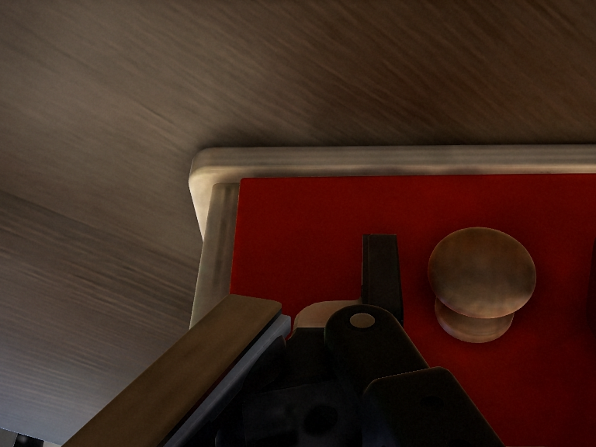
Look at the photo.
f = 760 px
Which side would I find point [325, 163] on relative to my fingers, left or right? Left.
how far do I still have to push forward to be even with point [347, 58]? About 3.8 cm.
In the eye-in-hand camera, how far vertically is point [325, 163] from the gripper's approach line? 1.1 cm up.
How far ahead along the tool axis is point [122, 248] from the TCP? About 7.3 cm.
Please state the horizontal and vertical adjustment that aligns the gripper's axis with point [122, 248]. 10.7 cm left / 2.7 cm down.
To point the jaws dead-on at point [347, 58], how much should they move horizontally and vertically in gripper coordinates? 3.2 cm left / 4.1 cm up.
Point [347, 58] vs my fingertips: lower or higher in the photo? Higher.
